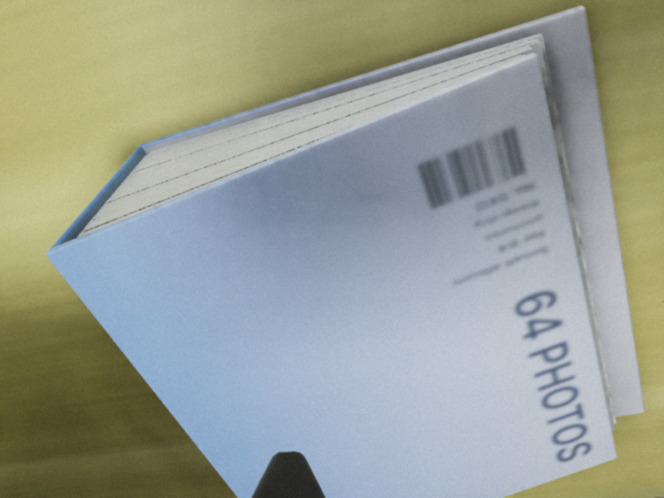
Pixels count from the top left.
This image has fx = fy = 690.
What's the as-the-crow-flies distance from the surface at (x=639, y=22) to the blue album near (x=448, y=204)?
About 62 mm
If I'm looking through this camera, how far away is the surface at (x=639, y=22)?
About 163 mm
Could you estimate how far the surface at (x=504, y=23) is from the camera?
About 166 mm
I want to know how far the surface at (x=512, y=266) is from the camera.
About 183 mm
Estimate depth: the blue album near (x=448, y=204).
About 169 mm
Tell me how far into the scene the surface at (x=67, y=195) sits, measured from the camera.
About 208 mm
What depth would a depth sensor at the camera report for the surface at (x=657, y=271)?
About 210 mm
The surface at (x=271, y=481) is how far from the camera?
About 96 mm
